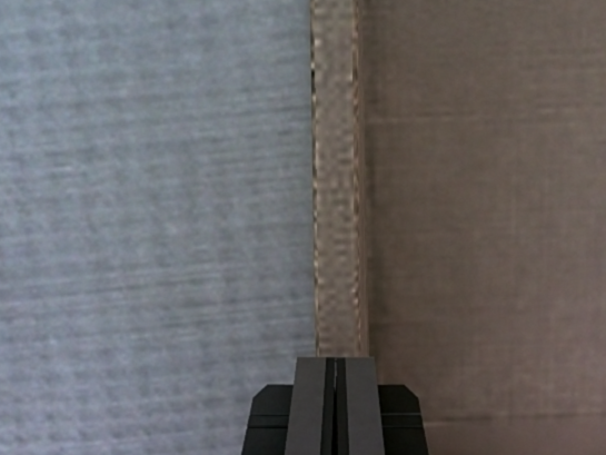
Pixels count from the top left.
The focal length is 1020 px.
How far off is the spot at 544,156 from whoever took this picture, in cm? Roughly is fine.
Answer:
Its depth is about 34 centimeters.
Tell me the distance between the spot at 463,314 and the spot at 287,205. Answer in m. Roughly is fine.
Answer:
About 0.07 meters apart.
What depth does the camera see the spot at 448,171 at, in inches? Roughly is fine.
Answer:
Depth: 14 inches.
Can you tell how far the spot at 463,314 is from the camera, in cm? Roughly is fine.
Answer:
Roughly 36 centimeters from the viewpoint.
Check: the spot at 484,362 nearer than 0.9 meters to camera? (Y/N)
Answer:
Y.
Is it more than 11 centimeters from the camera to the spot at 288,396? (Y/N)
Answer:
Y.
